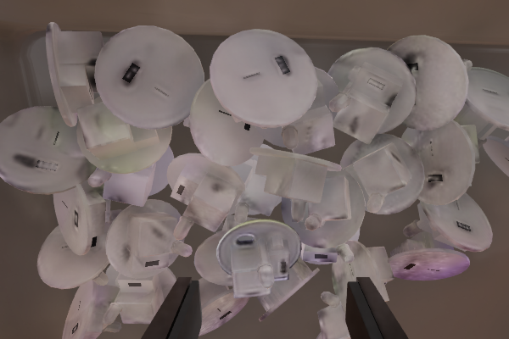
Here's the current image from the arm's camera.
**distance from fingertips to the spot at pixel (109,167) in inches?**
~2.9 inches

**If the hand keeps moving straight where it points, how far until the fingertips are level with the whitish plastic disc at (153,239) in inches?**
~1.1 inches

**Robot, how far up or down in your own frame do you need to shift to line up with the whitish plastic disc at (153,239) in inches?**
0.3 inches up

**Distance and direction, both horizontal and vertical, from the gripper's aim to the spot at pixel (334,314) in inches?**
1.1 inches right, then 1.3 inches down

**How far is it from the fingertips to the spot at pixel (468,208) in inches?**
~3.6 inches

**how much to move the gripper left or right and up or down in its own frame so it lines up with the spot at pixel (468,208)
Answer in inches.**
3.2 inches right, then 0.6 inches up

